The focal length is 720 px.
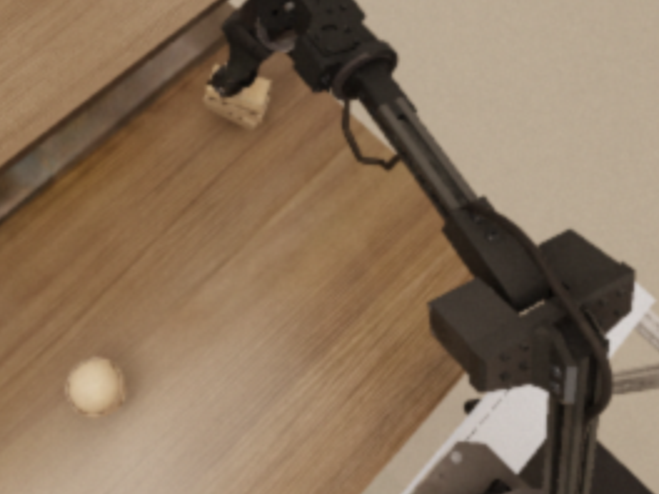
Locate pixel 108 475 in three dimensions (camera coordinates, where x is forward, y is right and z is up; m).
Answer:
(0.638, -0.195, -0.198)

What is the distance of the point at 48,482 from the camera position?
62.7cm

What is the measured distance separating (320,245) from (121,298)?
0.203 metres

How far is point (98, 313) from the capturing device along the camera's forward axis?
2.203 feet

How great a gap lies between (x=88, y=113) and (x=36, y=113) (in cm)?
14.9

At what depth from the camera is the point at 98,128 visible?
719mm

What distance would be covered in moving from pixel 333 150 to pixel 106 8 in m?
0.277

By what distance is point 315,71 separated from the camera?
18.77 inches

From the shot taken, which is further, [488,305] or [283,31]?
[283,31]

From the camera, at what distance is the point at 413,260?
2.435 feet

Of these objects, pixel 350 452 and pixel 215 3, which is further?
pixel 350 452

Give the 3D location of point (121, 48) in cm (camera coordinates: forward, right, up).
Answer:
(60.4, -18.5, 17.6)

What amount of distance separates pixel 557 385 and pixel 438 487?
31.6 centimetres

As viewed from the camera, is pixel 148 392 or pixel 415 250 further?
pixel 415 250

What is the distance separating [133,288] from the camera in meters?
0.684

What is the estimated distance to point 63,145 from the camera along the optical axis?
707 mm

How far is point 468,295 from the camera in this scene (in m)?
0.421
